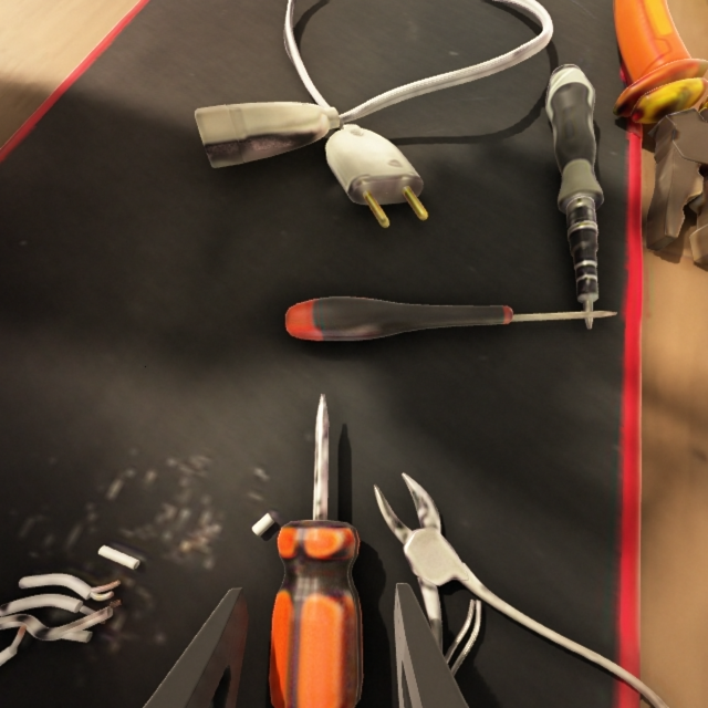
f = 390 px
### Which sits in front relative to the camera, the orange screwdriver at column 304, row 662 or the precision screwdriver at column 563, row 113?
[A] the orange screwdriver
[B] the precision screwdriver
[A]

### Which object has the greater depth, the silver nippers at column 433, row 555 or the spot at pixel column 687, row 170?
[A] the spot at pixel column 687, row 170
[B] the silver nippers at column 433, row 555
[A]

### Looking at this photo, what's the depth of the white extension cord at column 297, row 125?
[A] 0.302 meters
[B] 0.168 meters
[B]

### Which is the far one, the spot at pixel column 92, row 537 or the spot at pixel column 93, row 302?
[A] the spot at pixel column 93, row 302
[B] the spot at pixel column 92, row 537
[A]

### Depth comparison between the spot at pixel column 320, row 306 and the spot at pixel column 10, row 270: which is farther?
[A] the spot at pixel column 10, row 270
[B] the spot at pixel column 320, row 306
[A]

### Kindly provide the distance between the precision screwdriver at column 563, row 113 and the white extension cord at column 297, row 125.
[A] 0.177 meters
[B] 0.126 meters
[B]

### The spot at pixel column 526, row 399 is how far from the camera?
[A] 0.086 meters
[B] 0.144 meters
[B]

